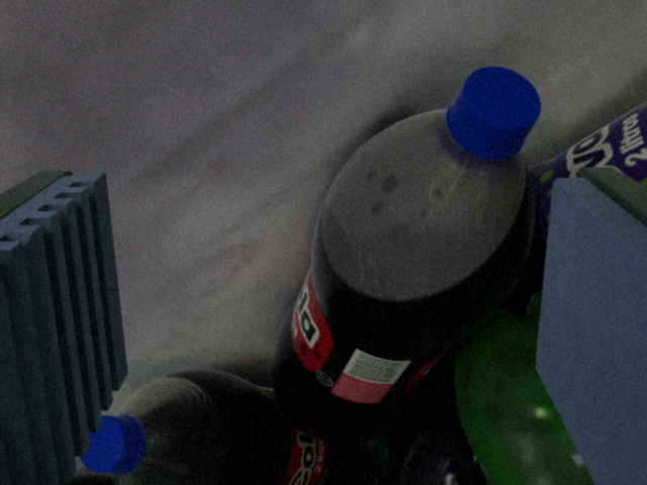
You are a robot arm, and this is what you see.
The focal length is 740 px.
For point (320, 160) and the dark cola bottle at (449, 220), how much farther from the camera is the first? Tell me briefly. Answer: 58 millimetres more distance.
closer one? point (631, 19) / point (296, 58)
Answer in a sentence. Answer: Pretty sure it's point (296, 58).
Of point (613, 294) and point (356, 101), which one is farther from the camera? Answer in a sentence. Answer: The farther one is point (356, 101).
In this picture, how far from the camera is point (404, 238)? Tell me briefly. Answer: 295 millimetres.
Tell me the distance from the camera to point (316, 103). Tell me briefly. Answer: Around 304 millimetres.
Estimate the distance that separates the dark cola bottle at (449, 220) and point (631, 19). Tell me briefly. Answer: Just about 150 millimetres.
